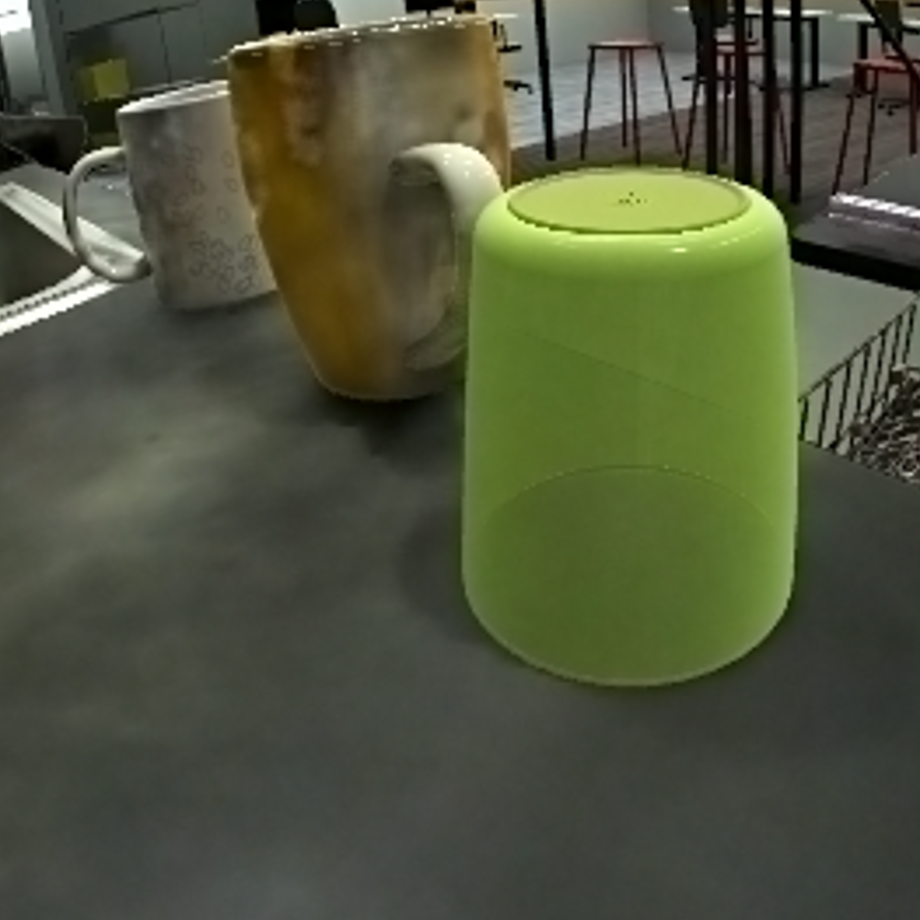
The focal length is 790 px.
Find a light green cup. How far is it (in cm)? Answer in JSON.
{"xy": [624, 449], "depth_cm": 12.5}
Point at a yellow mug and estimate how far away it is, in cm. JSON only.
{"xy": [369, 141], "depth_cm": 20.4}
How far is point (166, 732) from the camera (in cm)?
14.2
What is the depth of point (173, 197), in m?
0.322
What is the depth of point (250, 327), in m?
0.326
